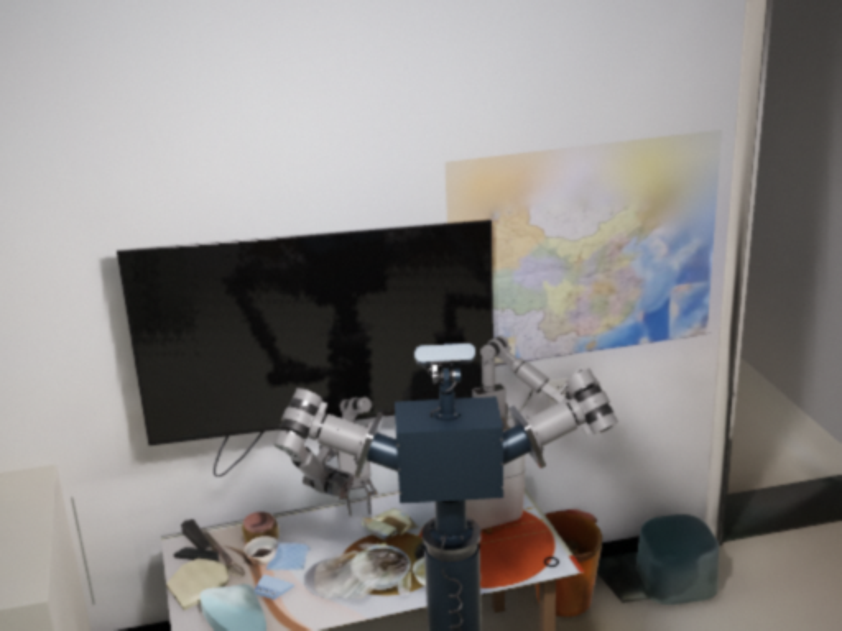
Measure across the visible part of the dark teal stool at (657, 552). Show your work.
Physical size ≈ 30.4 cm
Edge pixels: (657, 518), (657, 603)
Size in pixels = 603 − 518 = 85 px
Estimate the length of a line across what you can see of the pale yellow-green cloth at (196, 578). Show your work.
Physical size ≈ 18.2 cm
Edge pixels: (172, 595), (220, 563)
Size in pixels = √((220 − 172)² + (595 − 563)²) = 58 px
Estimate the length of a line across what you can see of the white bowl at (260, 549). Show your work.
Physical size ≈ 10.1 cm
Edge pixels: (245, 550), (277, 550)
Size in pixels = 277 − 245 = 32 px
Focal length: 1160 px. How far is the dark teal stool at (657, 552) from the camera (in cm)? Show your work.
Distance from the camera = focal length × physical size ÷ size in pixels = 1160 × 30.4 ÷ 85 = 414.9 cm
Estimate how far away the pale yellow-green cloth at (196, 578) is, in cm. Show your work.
Distance from the camera = focal length × physical size ÷ size in pixels = 1160 × 18.2 ÷ 58 = 364.0 cm
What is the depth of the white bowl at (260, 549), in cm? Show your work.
Distance from the camera = focal length × physical size ÷ size in pixels = 1160 × 10.1 ÷ 32 = 366.1 cm
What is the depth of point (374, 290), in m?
3.55
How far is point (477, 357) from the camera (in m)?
3.75
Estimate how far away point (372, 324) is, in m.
3.60
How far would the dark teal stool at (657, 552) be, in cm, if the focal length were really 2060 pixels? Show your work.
Distance from the camera = focal length × physical size ÷ size in pixels = 2060 × 30.4 ÷ 85 = 736.8 cm
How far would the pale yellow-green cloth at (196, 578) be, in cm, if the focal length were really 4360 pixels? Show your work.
Distance from the camera = focal length × physical size ÷ size in pixels = 4360 × 18.2 ÷ 58 = 1368.1 cm
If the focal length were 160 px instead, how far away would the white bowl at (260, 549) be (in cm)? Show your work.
Distance from the camera = focal length × physical size ÷ size in pixels = 160 × 10.1 ÷ 32 = 50.5 cm
